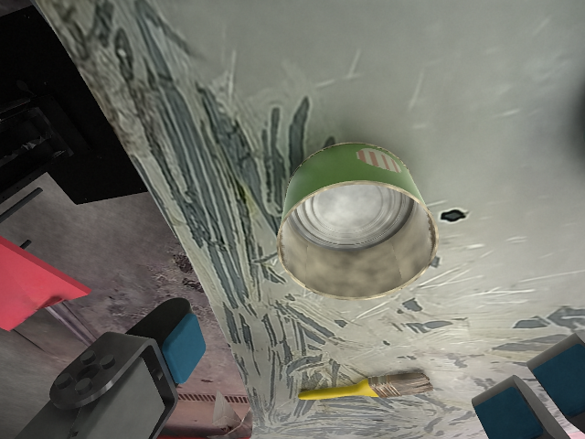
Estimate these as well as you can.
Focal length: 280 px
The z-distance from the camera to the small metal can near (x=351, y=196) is 220 millimeters.
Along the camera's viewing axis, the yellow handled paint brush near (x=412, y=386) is 389 millimeters out.
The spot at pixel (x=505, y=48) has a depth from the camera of 159 millimeters.
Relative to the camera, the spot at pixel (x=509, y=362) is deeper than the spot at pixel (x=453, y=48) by 193 millimeters.
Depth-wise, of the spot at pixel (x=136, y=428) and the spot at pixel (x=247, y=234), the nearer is the spot at pixel (x=136, y=428).
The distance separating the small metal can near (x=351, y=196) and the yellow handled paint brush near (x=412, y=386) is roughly 321 millimeters.
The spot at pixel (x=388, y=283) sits 210 millimeters from the camera.
